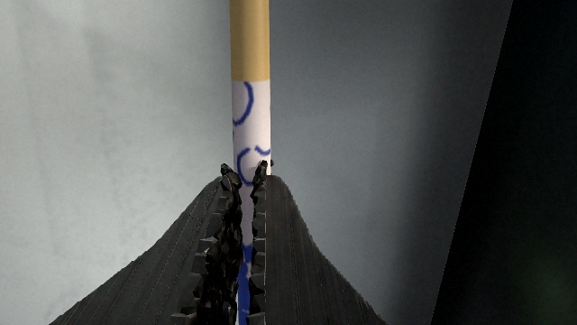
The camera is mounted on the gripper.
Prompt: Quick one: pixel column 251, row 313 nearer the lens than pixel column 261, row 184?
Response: Yep

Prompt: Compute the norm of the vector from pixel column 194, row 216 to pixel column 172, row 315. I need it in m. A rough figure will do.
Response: Around 0.03m

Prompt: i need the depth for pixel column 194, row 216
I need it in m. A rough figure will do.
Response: Around 0.09m

